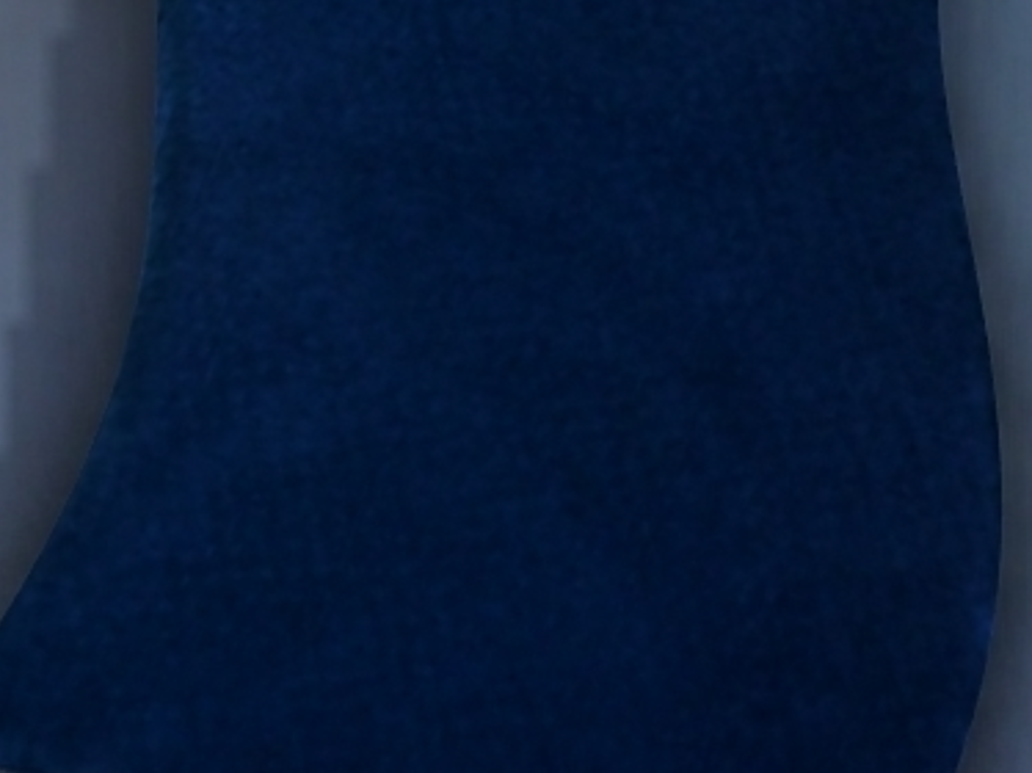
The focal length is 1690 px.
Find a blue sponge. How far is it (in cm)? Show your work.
Location: (666, 222)
Endpoints: (154, 120), (987, 336)
Apparent size = √((987 - 154)² + (336 - 120)²) = 861 px
Real size ≈ 6.3 cm
Depth = focal length · real size / apparent size = 1690 · 6.3 / 861 = 12.4 cm
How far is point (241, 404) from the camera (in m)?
0.118
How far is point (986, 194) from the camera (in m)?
0.143
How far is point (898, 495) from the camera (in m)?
0.116
